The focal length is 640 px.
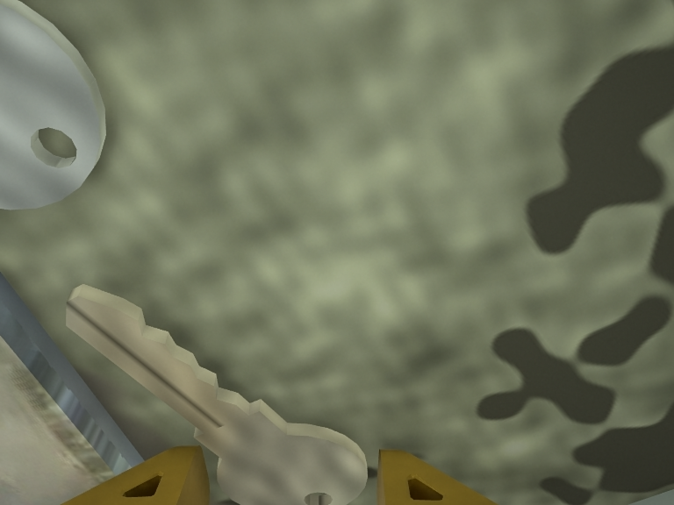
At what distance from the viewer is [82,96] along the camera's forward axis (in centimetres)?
6.6

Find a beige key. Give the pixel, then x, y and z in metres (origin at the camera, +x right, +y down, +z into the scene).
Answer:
[245,445], at (-0.014, 0.030, 0.101)

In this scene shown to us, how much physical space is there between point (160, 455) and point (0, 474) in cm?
2.5

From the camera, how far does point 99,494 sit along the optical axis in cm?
9.2

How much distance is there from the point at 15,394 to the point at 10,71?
46mm

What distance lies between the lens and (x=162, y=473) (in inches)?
3.81

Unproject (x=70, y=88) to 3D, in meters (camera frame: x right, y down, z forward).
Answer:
(-0.027, -0.017, 0.066)

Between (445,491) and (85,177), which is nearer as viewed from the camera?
(85,177)

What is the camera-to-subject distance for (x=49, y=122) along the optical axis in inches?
2.69

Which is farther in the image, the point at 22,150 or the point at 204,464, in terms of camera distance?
the point at 204,464

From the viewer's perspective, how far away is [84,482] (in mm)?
102

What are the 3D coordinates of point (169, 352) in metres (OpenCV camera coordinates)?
(-0.022, 0.013, 0.086)

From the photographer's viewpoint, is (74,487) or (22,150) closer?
(22,150)

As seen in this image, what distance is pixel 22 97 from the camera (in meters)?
0.067

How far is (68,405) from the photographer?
92 millimetres

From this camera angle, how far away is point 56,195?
7.4 centimetres

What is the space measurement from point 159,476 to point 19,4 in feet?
0.221
